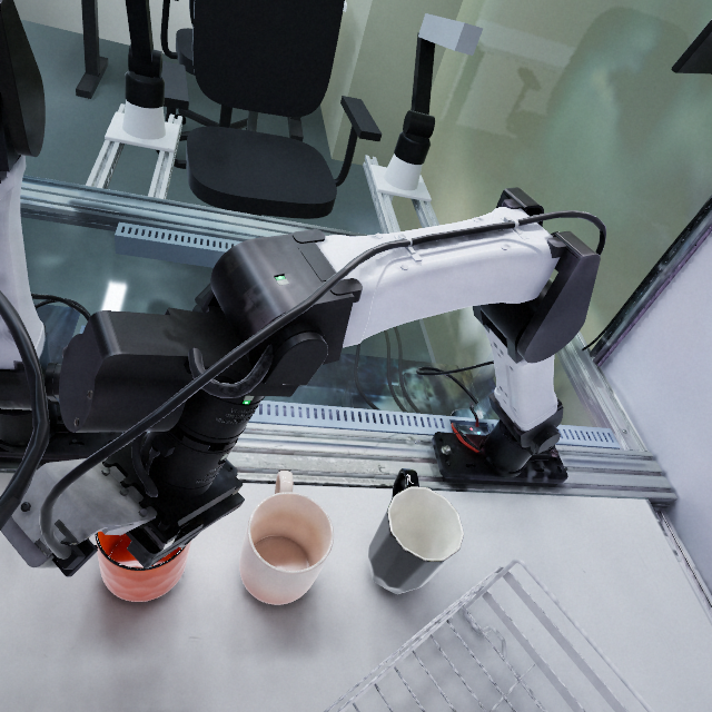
> the surface at (115,155) vs the white dish rack at (537,613), which is further away
the surface at (115,155)
> What distance separates the pink cup at (266,567) from the camera? No need to be exact.
53 cm
> Depth to the black cup at (434,530), please. No need to be exact.
63 cm
